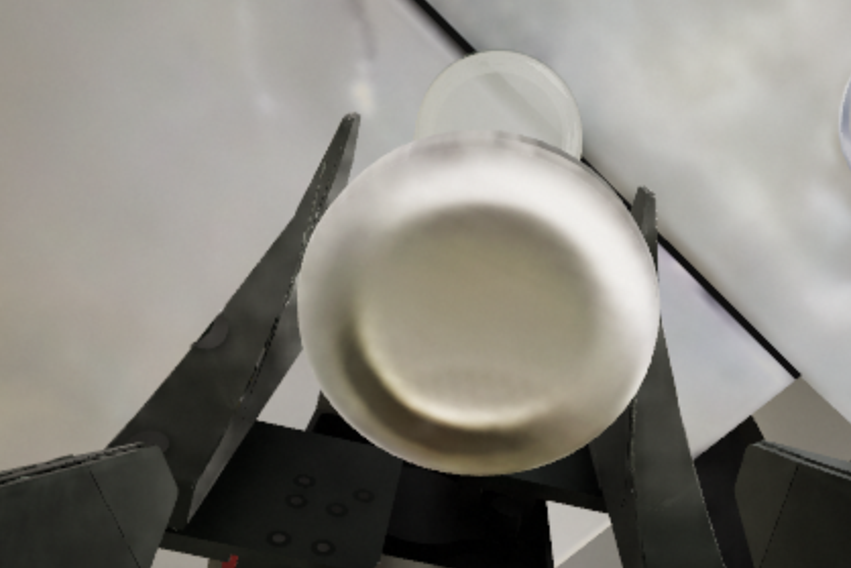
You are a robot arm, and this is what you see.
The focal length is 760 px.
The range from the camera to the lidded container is 13 cm.
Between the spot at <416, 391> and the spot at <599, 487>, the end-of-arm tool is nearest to the spot at <416, 391>.
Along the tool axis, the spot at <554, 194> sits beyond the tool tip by 3 cm.
